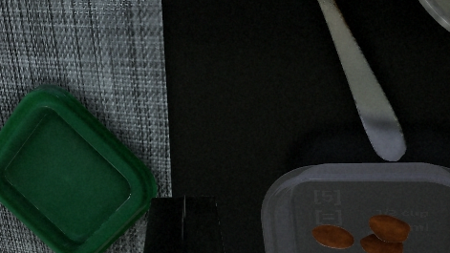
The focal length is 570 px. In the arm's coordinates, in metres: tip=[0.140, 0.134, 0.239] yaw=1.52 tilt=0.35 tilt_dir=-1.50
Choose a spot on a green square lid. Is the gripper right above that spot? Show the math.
Green square lid: pixel (84, 200)
Where the gripper would land: (294, 63)
Error right in the image ≈ -0.108 m
Error up in the image ≈ -0.089 m
Image right, in the arm's axes = (cos(yaw), sin(yaw)) = (cos(1.52), sin(1.52)) = (0.051, 0.999)
Image up, in the arm's axes = (-sin(yaw), cos(yaw)) = (-0.999, 0.051)
Move = error right × image right + error up × image up = -0.108 × (0.051, 0.999) + (-0.089) × (-0.999, 0.051) = (0.083, -0.112) m
Goal = tip + move = (0.140, 0.134) + (0.083, -0.112) = (0.223, 0.022) m
Length of the move = √(0.083² + (-0.112)²) = 0.139 m
Lined up (within 0.02 m)? 0.139 ≥ 0.02, so no
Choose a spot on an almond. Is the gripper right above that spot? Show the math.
Almond: pixel (391, 228)
Where the gripper would land: (294, 63)
Error right in the image ≈ 0.052 m
Error up in the image ≈ -0.067 m
Image right, in the arm's axes = (cos(yaw), sin(yaw)) = (cos(1.52), sin(1.52)) = (0.051, 0.999)
Image up, in the arm's axes = (-sin(yaw), cos(yaw)) = (-0.999, 0.051)
Move = error right × image right + error up × image up = 0.052 × (0.051, 0.999) + (-0.067) × (-0.999, 0.051) = (0.070, 0.049) m
Goal = tip + move = (0.140, 0.134) + (0.070, 0.049) = (0.210, 0.183) m
Length of the move = √(0.070² + 0.049²) = 0.085 m
Lined up (within 0.02 m)? 0.085 ≥ 0.02, so no
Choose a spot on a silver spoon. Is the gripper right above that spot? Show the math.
Silver spoon: pixel (388, 138)
Where the gripper would land: (294, 63)
Error right in the image ≈ 0.044 m
Error up in the image ≈ -0.027 m
Image right, in the arm's axes = (cos(yaw), sin(yaw)) = (cos(1.52), sin(1.52)) = (0.051, 0.999)
Image up, in the arm's axes = (-sin(yaw), cos(yaw)) = (-0.999, 0.051)
Move = error right × image right + error up × image up = 0.044 × (0.051, 0.999) + (-0.027) × (-0.999, 0.051) = (0.029, 0.043) m
Goal = tip + move = (0.140, 0.134) + (0.029, 0.043) = (0.169, 0.177) m
Length of the move = √(0.029² + 0.043²) = 0.052 m
Lined up (within 0.02 m)? 0.052 ≥ 0.02, so no
